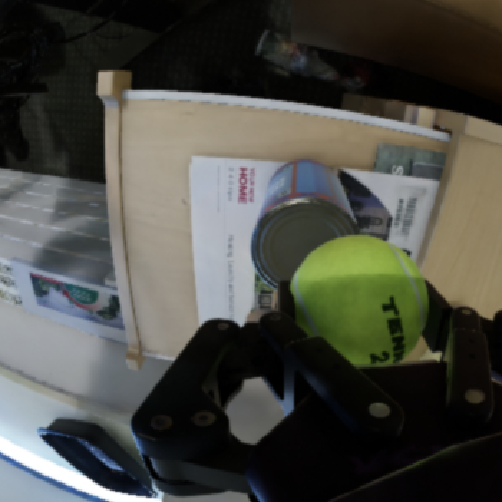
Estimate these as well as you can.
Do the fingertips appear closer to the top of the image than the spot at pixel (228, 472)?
Yes

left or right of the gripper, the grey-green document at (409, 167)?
Right

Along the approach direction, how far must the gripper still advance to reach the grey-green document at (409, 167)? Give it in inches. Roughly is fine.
6 inches

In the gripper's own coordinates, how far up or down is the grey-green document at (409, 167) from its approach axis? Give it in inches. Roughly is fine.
2 inches up

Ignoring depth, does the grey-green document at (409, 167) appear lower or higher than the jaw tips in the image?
Higher

